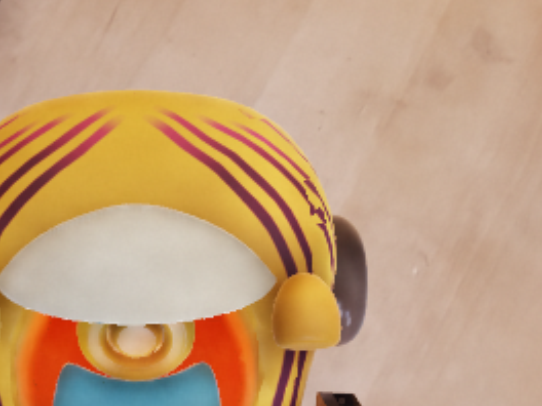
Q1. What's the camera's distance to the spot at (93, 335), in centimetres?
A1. Depth: 17.9 cm.

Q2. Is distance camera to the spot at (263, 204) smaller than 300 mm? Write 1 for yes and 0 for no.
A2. 1

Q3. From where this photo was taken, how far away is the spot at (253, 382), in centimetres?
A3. Somewhere near 18.6 cm.

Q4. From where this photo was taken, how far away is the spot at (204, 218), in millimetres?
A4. Estimated at 182 mm.

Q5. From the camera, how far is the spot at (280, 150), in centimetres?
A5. 19.7 cm or so.

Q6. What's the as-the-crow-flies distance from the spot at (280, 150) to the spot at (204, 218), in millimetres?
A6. approx 24 mm

